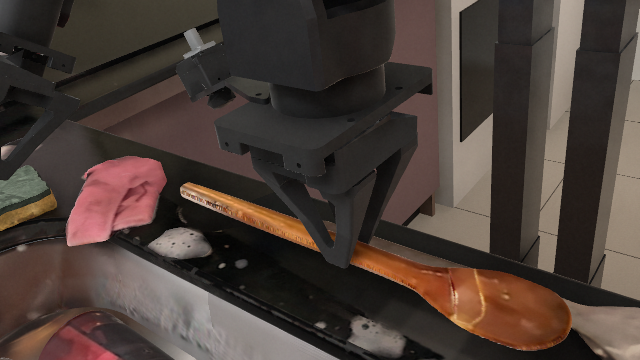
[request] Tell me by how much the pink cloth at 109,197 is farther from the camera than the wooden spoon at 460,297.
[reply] About 9.3 inches.
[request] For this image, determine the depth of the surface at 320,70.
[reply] About 8.9 inches.
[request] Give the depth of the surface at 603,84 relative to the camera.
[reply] About 24.6 inches.
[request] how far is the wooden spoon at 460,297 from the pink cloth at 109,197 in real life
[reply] About 14.1 inches.
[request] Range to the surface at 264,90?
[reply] About 11.3 inches.
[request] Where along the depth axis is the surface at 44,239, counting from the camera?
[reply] About 20.4 inches.
